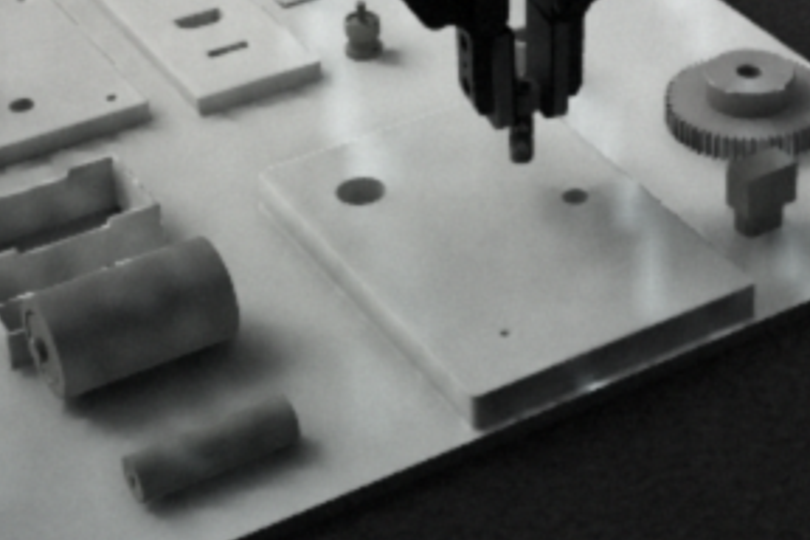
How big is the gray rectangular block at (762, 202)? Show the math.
Actual size ≈ 2.9 cm
Edge pixels: (762, 152), (762, 236)
Size in pixels = 236 - 152 = 84 px
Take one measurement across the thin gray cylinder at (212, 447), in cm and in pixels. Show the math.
Actual size ≈ 5.2 cm
Edge pixels: (127, 482), (294, 414)
Size in pixels = sqrt((294 - 127)^2 + (482 - 414)^2) = 180 px
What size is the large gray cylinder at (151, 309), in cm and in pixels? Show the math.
Actual size ≈ 6.3 cm
Edge pixels: (31, 352), (232, 281)
Size in pixels = sqrt((232 - 31)^2 + (352 - 281)^2) = 213 px
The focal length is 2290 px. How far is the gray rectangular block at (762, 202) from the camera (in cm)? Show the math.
Distance from the camera = focal length * actual size / size in pixels = 2290 * 2.9 / 84 = 79.1 cm
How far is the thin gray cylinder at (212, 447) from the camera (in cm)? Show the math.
Distance from the camera = focal length * actual size / size in pixels = 2290 * 5.2 / 180 = 66.2 cm
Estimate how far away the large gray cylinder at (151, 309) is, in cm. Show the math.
Distance from the camera = focal length * actual size / size in pixels = 2290 * 6.3 / 213 = 67.7 cm
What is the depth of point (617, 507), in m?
0.673
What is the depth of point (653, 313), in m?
0.721
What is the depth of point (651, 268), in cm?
74.1
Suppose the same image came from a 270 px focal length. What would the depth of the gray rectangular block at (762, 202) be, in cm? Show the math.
Distance from the camera = focal length * actual size / size in pixels = 270 * 2.9 / 84 = 9.3 cm
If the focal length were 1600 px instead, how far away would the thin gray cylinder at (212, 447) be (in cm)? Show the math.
Distance from the camera = focal length * actual size / size in pixels = 1600 * 5.2 / 180 = 46.2 cm
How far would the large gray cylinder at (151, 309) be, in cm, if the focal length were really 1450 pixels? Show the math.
Distance from the camera = focal length * actual size / size in pixels = 1450 * 6.3 / 213 = 42.9 cm
